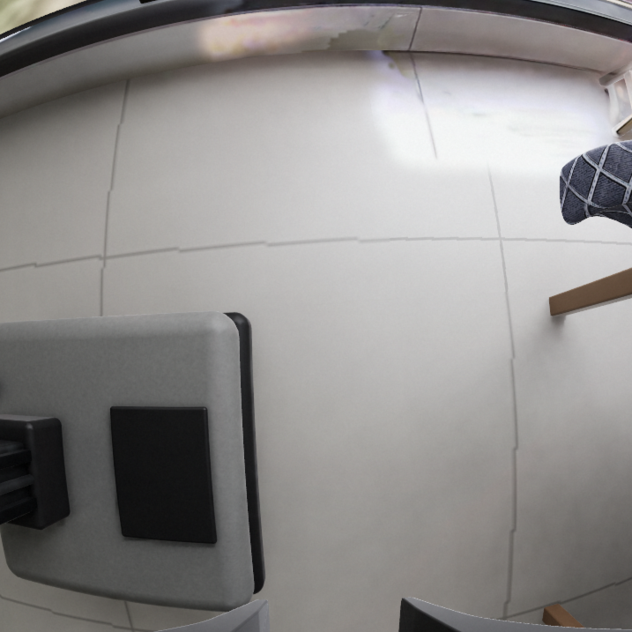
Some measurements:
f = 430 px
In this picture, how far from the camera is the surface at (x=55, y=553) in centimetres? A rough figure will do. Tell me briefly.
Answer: 53 cm.
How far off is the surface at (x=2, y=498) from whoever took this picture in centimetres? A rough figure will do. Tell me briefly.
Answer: Somewhere near 40 cm.
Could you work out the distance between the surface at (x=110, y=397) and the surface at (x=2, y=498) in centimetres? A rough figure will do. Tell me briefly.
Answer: About 22 cm, straight-line.
